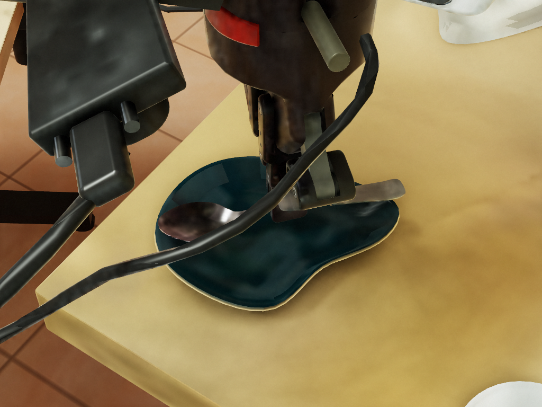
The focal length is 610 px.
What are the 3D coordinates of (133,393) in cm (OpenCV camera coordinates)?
(-27.9, 38.4, 124.2)

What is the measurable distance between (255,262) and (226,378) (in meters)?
0.074

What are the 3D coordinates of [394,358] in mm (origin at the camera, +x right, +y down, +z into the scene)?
(71, 88, 350)

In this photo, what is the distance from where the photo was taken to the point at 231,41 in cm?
24.5

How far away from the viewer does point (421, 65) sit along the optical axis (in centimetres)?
52.8

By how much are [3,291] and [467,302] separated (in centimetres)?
29.6

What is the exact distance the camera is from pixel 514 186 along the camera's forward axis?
0.447m

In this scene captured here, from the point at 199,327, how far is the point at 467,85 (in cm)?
31.6

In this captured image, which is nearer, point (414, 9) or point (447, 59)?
point (447, 59)

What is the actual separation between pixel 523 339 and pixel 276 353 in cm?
15.0

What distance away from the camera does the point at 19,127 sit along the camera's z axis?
167.2cm

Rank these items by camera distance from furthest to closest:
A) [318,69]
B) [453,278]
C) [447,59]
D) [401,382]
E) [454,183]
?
[447,59] > [454,183] > [453,278] > [401,382] > [318,69]

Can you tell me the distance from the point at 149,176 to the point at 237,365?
0.488 ft

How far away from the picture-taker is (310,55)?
0.241 metres

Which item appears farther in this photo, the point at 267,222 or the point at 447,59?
the point at 447,59

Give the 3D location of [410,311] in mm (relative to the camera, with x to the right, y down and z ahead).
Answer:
(84, 65, 371)

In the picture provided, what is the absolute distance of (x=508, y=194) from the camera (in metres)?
0.442

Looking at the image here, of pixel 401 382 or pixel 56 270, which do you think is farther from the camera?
pixel 56 270

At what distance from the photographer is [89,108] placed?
0.586ft

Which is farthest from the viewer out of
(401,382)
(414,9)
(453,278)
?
(414,9)

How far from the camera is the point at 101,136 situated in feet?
0.568

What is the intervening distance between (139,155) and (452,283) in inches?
53.64

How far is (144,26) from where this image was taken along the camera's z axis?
0.189m
